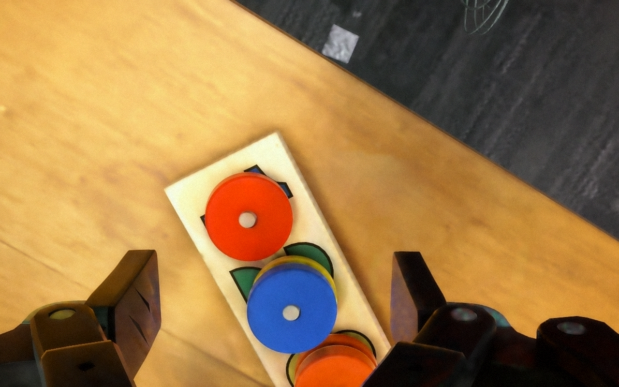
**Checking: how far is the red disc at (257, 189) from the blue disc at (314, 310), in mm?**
Around 54 millimetres

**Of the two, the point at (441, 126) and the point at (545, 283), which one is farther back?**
The point at (441, 126)

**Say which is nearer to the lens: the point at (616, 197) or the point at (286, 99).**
The point at (286, 99)

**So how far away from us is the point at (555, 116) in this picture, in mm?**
Around 1172 millimetres

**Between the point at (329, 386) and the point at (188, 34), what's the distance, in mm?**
Around 158 millimetres

